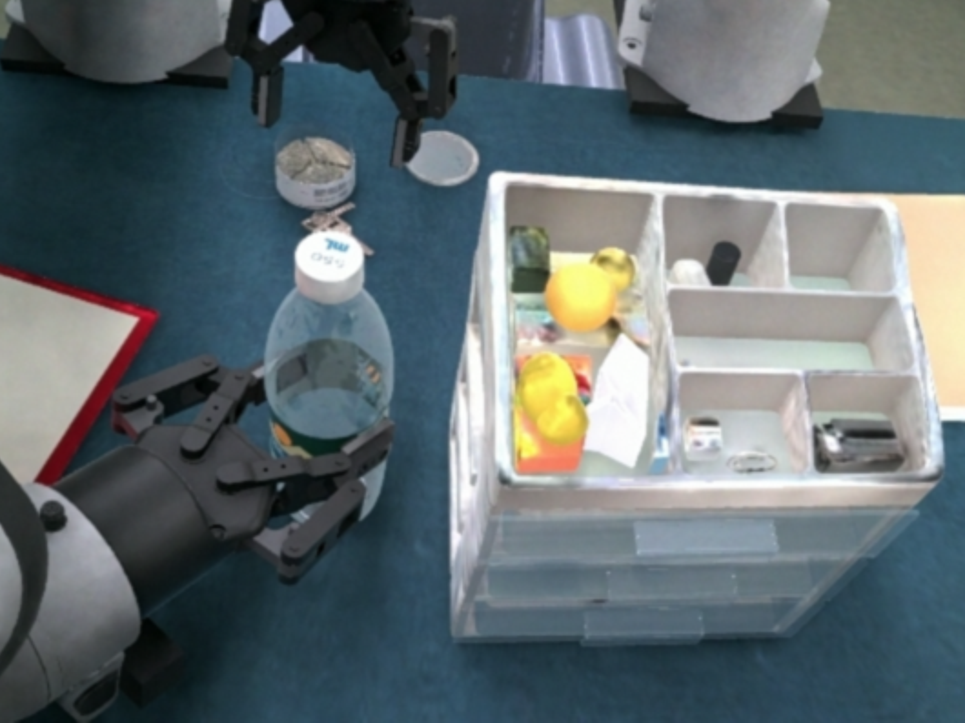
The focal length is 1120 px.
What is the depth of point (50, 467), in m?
0.674
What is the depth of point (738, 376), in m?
0.529
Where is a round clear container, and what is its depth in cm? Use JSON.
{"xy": [312, 126], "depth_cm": 85.1}
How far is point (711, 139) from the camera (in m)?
0.965
